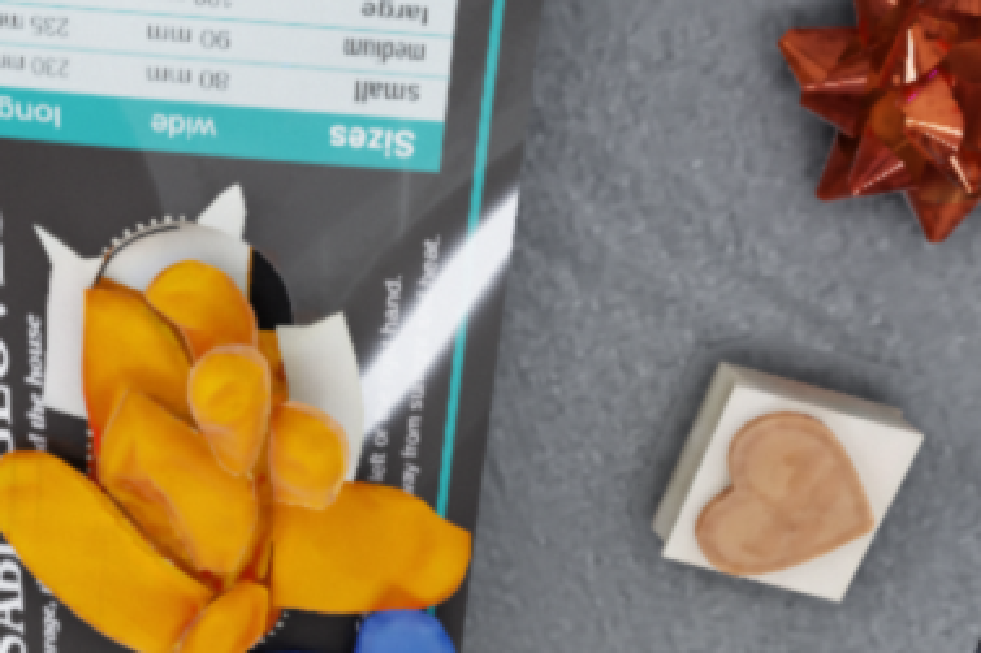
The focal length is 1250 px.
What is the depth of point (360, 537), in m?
0.281
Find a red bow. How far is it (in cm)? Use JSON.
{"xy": [901, 100], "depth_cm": 27.1}
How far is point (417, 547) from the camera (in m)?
0.284
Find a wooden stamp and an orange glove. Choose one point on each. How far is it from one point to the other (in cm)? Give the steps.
Wooden stamp: pixel (776, 511), depth ≈ 32.0 cm
Orange glove: pixel (266, 487), depth ≈ 27.2 cm
Offset in the image plane ≈ 12.8 cm
Depth offset = 32.0 − 27.2 = 4.8 cm
Straight-line distance = √(offset in the image plane² + depth offset²) = √(12.8² + 4.8²) = 13.7 cm
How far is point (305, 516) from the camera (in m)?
0.273
